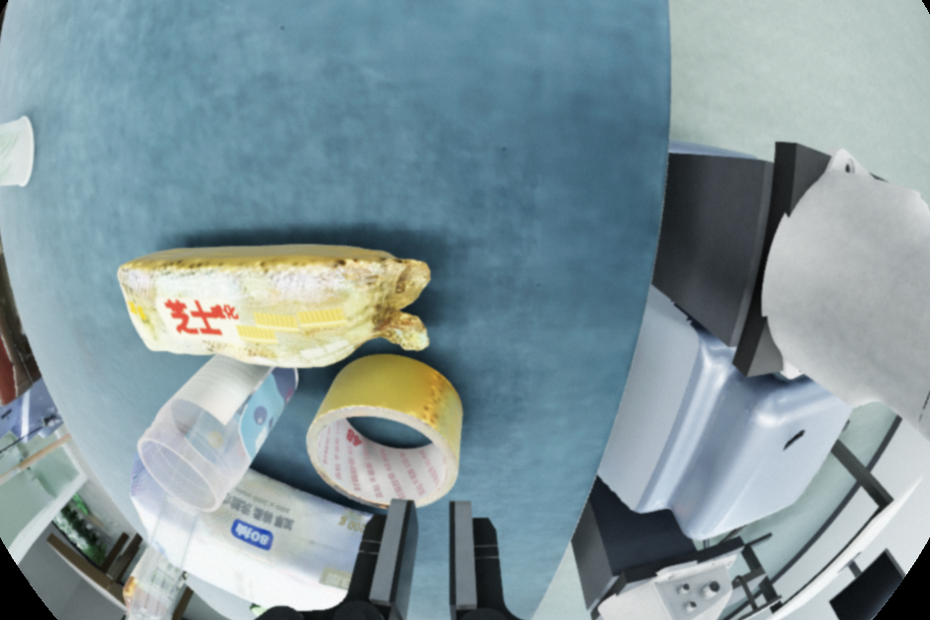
In a straight line, how far is the yellow snack pack near (297, 310) from the fingertips? Give it in cm. Answer in JSON.
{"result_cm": 11.0}
I want to know the distance between the gripper fingertips and pixel (115, 286). Give it in cm. Answer in JSON.
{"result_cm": 31.1}
how far pixel (444, 55) from gripper fingers
Give it in cm. Answer in JSON.
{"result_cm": 20.7}
